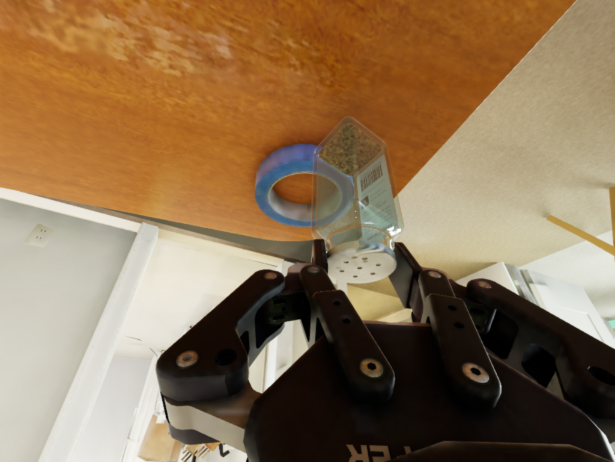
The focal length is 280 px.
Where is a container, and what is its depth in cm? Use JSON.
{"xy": [361, 171], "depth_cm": 16.1}
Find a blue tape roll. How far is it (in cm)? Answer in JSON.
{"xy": [300, 218], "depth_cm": 33.4}
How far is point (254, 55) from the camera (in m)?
0.21
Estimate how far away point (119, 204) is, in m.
0.35
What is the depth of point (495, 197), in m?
1.47
